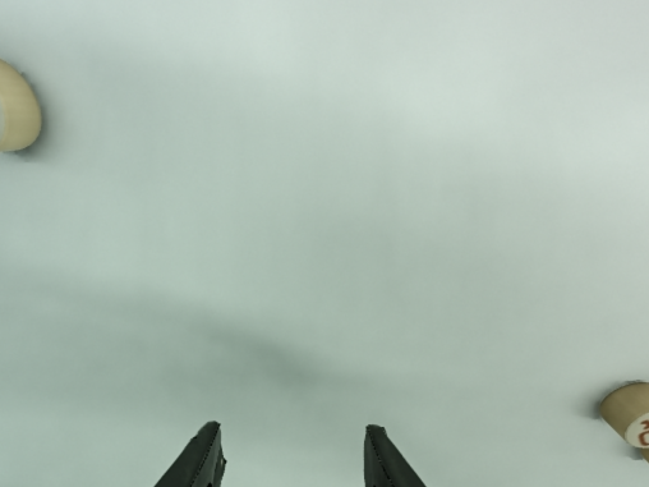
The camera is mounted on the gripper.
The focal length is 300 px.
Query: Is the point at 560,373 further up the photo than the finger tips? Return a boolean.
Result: True
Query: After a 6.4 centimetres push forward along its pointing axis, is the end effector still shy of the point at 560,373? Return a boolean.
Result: False
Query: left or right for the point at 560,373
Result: right
